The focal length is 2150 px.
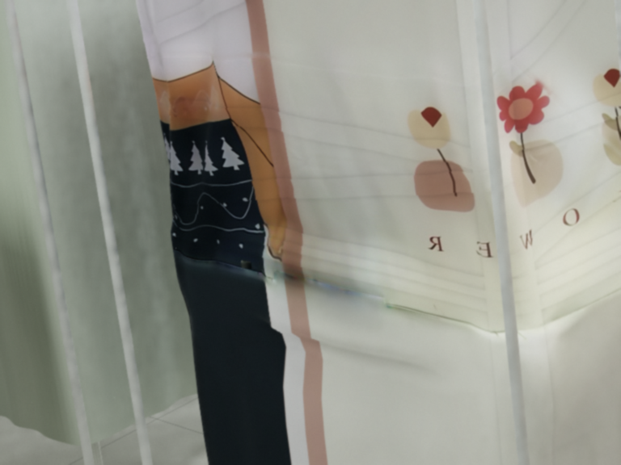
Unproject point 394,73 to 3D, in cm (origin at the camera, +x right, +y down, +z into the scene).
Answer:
(15.1, -28.8, 387.2)

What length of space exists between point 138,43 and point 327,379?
1017 mm

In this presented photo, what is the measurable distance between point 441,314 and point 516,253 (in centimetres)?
22.5

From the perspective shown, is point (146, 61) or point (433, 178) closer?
point (433, 178)

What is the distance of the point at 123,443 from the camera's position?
5.403 metres

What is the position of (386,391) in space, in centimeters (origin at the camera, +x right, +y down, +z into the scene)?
(14.8, 31.1, 420.6)

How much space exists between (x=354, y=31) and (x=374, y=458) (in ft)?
2.959

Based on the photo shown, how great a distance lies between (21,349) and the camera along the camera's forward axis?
503.3 cm

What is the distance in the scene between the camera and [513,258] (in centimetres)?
385.5

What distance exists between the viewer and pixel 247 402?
4507 mm

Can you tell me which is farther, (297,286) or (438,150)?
(297,286)

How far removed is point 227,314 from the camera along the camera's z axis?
4464 millimetres

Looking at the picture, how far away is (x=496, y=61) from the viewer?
3795mm

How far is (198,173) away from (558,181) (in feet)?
2.662

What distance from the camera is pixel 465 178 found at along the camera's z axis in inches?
151.30

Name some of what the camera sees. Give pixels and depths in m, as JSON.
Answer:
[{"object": "booth curtain", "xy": [148, 32], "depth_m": 4.379}]

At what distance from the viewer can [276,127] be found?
164.61 inches
